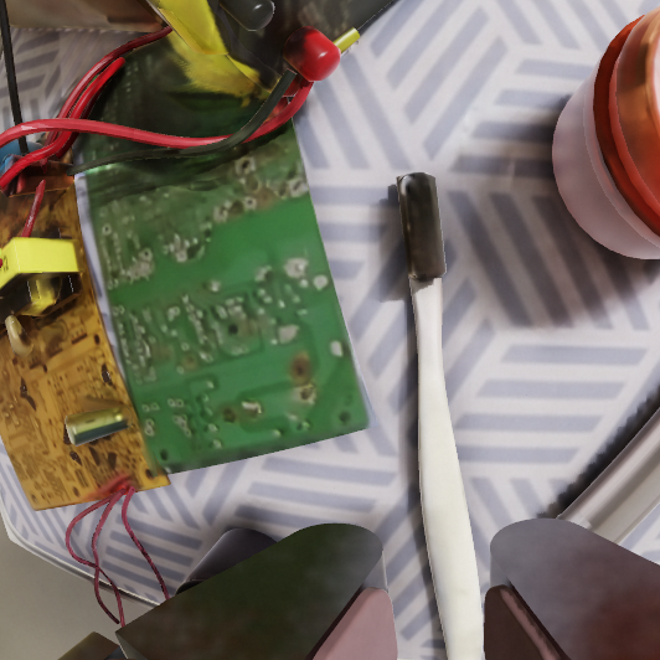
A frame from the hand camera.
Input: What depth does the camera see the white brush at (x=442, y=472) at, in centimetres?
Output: 13.4cm
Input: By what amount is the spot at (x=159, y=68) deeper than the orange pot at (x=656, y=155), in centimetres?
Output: 8.6cm
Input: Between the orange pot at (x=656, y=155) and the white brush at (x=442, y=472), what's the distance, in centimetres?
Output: 10.6cm
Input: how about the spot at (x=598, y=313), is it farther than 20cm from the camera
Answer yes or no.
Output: no
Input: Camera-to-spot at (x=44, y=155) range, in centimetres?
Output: 13.8cm
